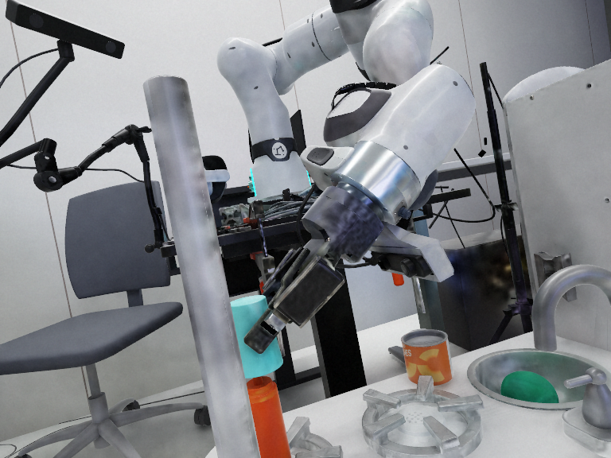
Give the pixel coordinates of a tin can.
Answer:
[436,362]

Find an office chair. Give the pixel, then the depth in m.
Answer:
[117, 230], 1.448 m

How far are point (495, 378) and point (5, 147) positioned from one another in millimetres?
1917

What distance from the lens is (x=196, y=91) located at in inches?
71.69

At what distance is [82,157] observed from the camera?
1.648m

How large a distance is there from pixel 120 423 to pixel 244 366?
1.158 meters

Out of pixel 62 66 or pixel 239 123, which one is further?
pixel 239 123

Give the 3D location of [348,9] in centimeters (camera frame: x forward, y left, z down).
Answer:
(68.5, -7.8, -40.6)

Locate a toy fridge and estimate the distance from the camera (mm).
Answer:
[526, 88], 616 mm

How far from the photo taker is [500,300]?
160.2 centimetres

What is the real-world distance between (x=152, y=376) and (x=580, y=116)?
184.2cm

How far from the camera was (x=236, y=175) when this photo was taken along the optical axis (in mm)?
1880

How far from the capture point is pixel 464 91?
0.381 meters

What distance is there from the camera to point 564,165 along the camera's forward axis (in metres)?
0.528

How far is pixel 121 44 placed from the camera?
2.209ft

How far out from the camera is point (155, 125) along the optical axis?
210 mm

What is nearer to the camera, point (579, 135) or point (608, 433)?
point (608, 433)

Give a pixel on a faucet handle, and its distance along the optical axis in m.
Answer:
(597, 415), 0.351 m

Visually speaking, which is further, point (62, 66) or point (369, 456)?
point (62, 66)

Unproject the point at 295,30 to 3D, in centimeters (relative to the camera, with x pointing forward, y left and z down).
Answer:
(84.1, 2.3, -44.9)

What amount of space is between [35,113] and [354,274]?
66.77 inches
